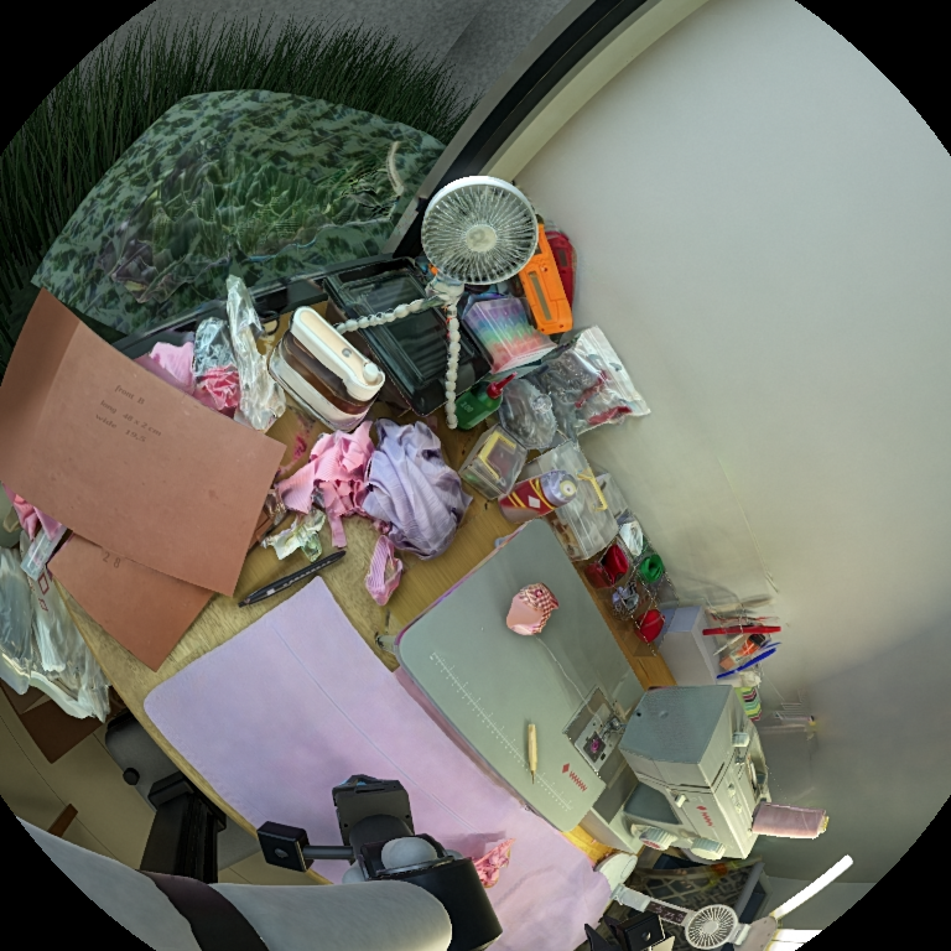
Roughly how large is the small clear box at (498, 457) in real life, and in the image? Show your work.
Actual size: about 8.8 cm
Edges: (478, 489), (511, 438)
Size in pixels = sqrt((511 - 478)^2 + (489 - 438)^2) = 61 px
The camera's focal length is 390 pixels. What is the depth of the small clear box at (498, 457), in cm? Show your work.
Distance = focal length * actual size / size in pixels = 390 * 8.8 / 61 = 56.3 cm
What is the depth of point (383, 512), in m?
0.446
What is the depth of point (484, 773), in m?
0.432
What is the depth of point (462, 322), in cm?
53.3
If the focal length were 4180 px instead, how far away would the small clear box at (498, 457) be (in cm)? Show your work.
Distance = focal length * actual size / size in pixels = 4180 * 8.8 / 61 = 603.0 cm
